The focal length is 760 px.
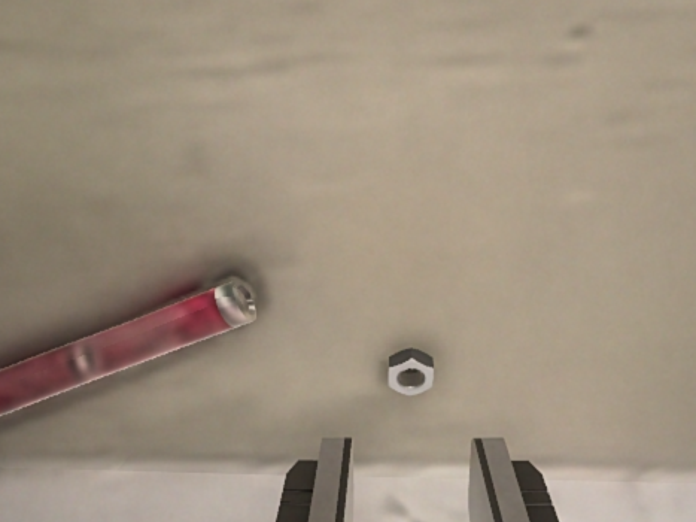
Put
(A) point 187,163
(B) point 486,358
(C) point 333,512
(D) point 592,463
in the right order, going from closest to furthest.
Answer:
(C) point 333,512 < (A) point 187,163 < (B) point 486,358 < (D) point 592,463

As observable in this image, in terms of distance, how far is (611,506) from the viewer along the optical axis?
0.227 m

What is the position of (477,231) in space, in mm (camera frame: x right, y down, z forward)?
(31, -7, 184)

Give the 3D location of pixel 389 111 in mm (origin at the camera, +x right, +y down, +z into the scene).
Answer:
(9, -33, 167)

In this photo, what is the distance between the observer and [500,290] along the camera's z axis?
194 millimetres

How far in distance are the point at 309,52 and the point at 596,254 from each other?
0.278 feet

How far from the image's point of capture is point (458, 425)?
22.3 cm

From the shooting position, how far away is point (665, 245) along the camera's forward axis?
0.604 ft

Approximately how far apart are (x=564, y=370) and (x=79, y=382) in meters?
0.131

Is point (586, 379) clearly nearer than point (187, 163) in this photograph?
No

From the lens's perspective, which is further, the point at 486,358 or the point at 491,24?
the point at 486,358

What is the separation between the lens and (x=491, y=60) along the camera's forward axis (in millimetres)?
160

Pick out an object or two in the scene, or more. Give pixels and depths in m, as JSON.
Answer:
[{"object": "loose nut", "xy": [404, 379], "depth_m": 0.208}]

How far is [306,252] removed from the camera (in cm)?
18.9

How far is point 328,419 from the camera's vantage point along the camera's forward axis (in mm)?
223

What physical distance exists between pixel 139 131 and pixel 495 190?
0.268 ft

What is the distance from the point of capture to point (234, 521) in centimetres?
22.4

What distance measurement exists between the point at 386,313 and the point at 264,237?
38 millimetres
